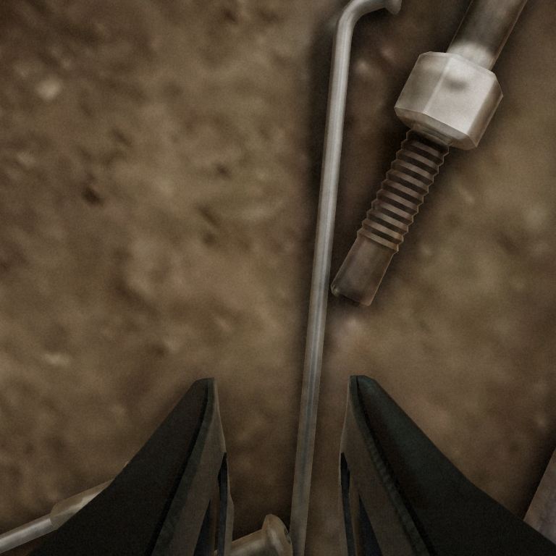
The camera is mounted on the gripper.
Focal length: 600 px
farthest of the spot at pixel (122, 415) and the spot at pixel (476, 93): the spot at pixel (122, 415)
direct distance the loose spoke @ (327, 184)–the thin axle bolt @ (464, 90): 3 cm
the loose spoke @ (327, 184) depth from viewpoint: 10 cm
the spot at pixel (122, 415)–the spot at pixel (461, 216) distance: 7 cm
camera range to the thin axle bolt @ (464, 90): 9 cm
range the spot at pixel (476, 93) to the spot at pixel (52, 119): 7 cm
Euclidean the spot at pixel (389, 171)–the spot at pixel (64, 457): 8 cm
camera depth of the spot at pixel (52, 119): 10 cm
